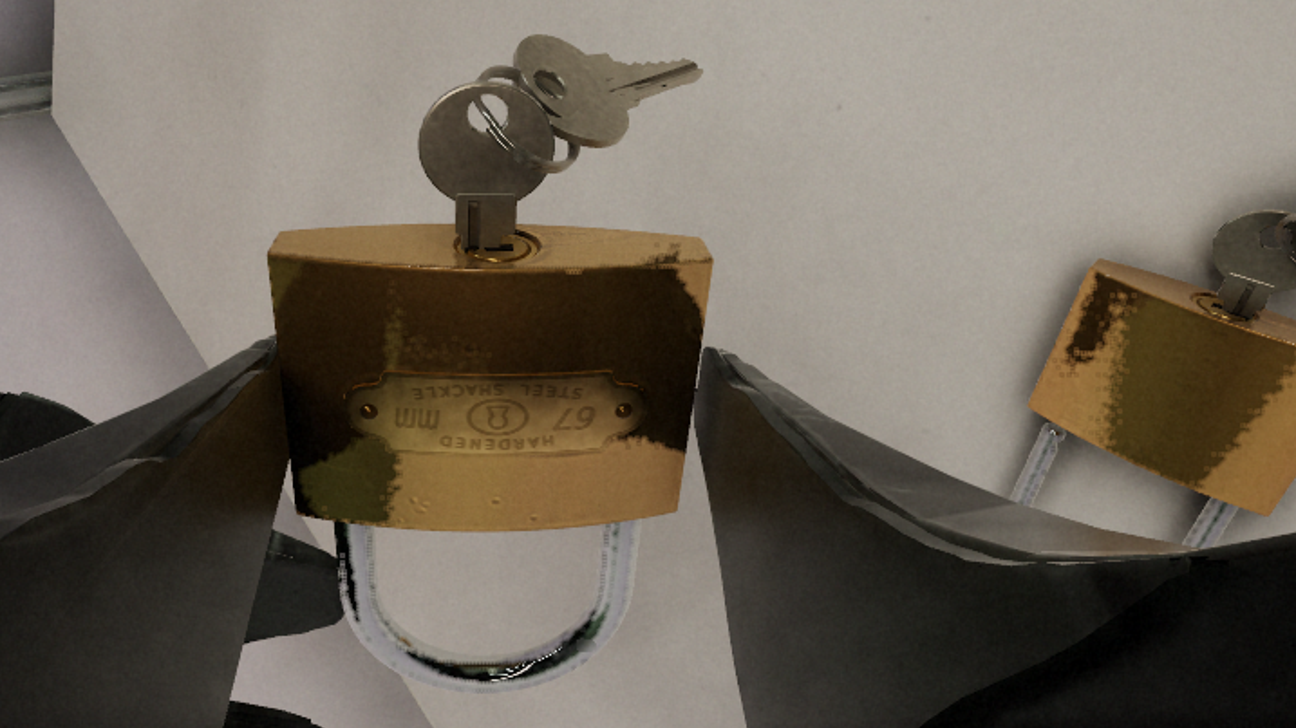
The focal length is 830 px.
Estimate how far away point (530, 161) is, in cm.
11.6
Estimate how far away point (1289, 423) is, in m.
0.189
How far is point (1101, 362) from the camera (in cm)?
21.1
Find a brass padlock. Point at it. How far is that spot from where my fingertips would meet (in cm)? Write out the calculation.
Where the fingertips would meet: at (495, 345), depth ~ 13.9 cm
Brass padlock: at (454, 430), depth ~ 13.1 cm
Ahead = object depth - fingertip depth = 13.1 - 13.9 = -0.8 cm
Right of the fingertips ~ -0.6 cm
Down from the fingertips ~ 1.3 cm
Straight-line distance = sqrt(ahead**2 + right**2 + down**2) = sqrt((-0.8)**2 + (-0.6)**2 + 1.3**2) = 1.6 cm
